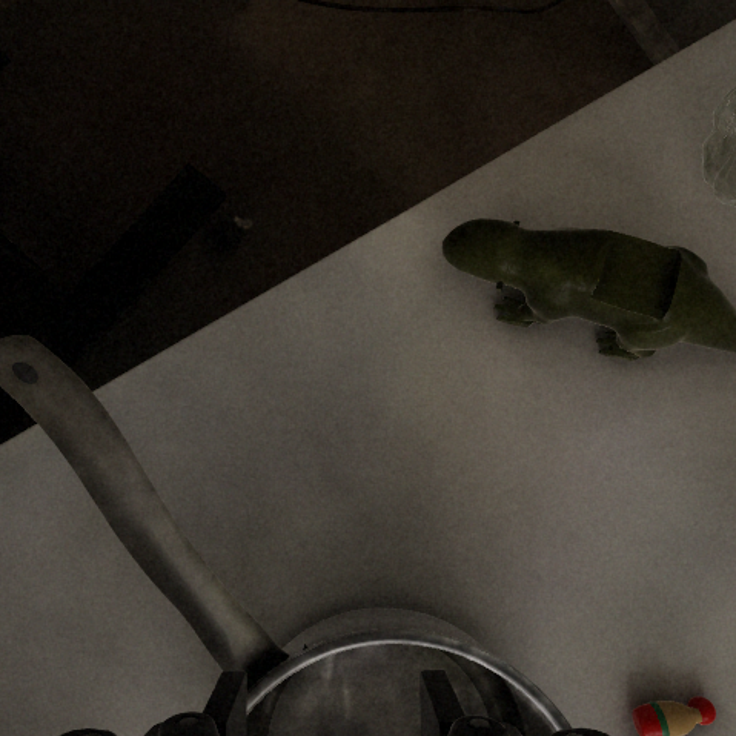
* **in-plane offset from the tool axis to the green dinosaur:** 11.3 cm to the right / 14.6 cm up.
* **left or right from the gripper to the point at (493, 349):** Right.
* **the point at (484, 400) L/R of the fingertips:** Right.
* **end-effector offset to the point at (66, 415):** 9.6 cm to the left / 8.2 cm up / 3.9 cm forward.
* **the green dinosaur distance along gripper axis:** 7.8 cm.
* **fingertip plane to the point at (493, 349):** 14.0 cm.
* **approach-axis distance from fingertips to the point at (484, 400):** 13.9 cm.
* **EE-frame vertical error the point at (484, 400):** 9.3 cm up.
